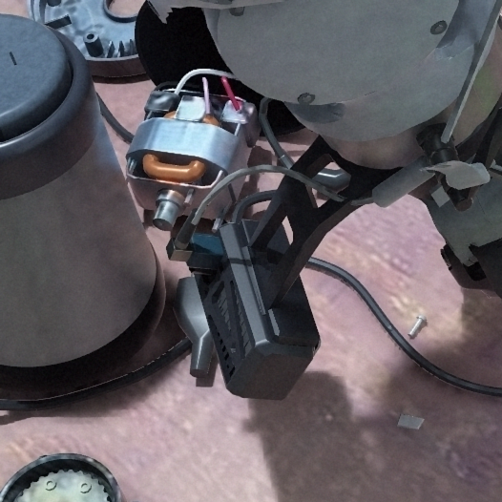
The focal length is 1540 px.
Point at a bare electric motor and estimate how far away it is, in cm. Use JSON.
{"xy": [163, 150], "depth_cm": 71.5}
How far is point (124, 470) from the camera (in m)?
0.674
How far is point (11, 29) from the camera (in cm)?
61.9
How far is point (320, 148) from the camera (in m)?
0.566
